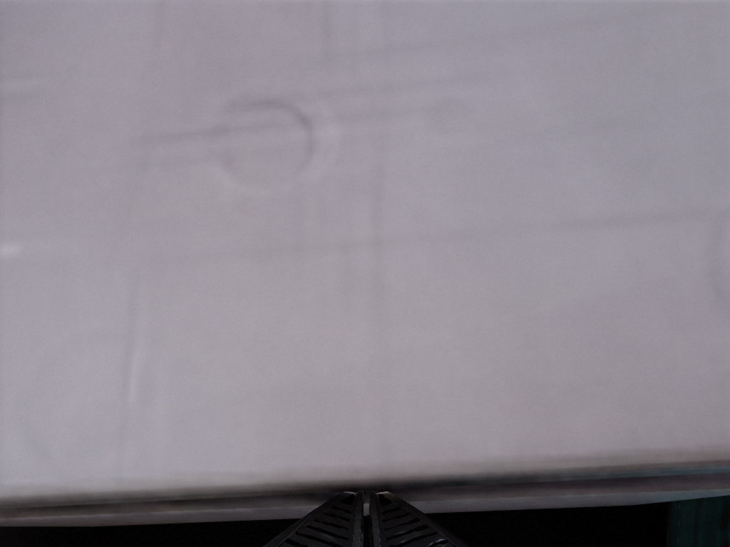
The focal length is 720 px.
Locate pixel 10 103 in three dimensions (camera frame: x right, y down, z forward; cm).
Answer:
(-9.1, -4.4, 18.4)

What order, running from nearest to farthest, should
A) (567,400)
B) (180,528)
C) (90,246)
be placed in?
(567,400), (90,246), (180,528)

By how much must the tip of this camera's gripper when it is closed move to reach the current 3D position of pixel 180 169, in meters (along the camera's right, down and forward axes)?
(-0.045, -0.078, 0.007)

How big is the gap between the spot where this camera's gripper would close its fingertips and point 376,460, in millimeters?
27

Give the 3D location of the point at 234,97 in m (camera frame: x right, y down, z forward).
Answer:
(-0.032, -0.044, 0.178)

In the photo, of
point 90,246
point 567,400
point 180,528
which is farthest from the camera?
point 180,528

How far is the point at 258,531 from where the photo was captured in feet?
1.136

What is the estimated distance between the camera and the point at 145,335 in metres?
0.157

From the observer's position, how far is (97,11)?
0.632 ft

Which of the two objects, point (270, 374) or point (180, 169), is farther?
point (180, 169)

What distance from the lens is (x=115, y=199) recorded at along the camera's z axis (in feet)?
0.560

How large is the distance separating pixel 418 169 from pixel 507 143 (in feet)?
0.070

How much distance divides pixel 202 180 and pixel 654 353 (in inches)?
4.23

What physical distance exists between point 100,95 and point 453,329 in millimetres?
108

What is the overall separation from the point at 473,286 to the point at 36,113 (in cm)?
11.9

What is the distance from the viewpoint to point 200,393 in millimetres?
152

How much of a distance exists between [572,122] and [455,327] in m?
0.057

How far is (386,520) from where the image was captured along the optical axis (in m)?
0.148

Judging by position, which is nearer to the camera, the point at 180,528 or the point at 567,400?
the point at 567,400

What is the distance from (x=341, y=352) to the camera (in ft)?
0.498

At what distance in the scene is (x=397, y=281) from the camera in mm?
157

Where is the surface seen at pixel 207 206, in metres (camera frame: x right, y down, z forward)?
(-0.037, -0.016, 0.168)

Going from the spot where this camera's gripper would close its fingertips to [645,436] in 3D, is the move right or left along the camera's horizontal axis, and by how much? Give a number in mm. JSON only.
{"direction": "right", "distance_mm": 54}

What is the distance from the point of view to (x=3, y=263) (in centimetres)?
16.7

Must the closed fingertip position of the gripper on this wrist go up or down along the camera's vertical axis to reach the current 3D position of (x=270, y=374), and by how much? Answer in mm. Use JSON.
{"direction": "up", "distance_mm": 32}

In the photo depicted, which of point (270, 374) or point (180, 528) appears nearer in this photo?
point (270, 374)

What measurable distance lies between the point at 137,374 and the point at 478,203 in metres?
0.084
